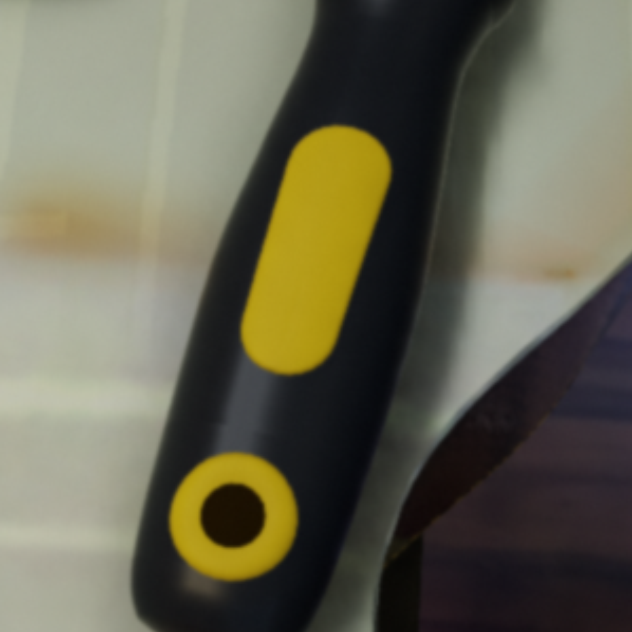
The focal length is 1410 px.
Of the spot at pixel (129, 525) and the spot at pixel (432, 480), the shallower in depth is the spot at pixel (129, 525).
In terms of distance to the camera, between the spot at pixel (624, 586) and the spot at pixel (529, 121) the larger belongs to the spot at pixel (624, 586).
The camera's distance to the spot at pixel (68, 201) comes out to 19.7 cm.
